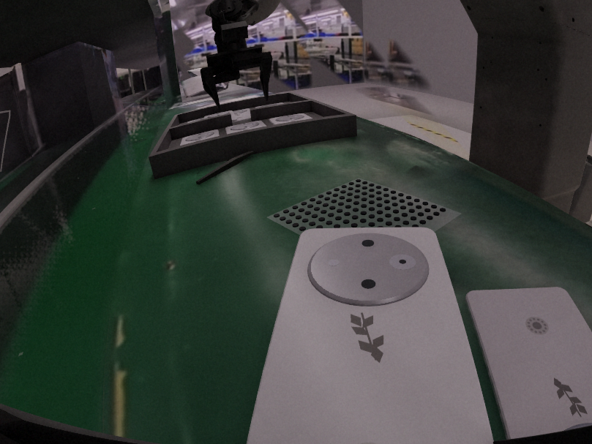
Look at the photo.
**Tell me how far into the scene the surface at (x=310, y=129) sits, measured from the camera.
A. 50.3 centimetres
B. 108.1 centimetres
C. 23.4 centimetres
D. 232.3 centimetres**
A. 50.3 centimetres

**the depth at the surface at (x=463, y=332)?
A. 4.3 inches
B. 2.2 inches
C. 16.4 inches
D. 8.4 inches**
A. 4.3 inches

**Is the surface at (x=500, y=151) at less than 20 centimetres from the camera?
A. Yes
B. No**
B. No

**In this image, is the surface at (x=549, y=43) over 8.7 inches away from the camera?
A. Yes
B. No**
A. Yes

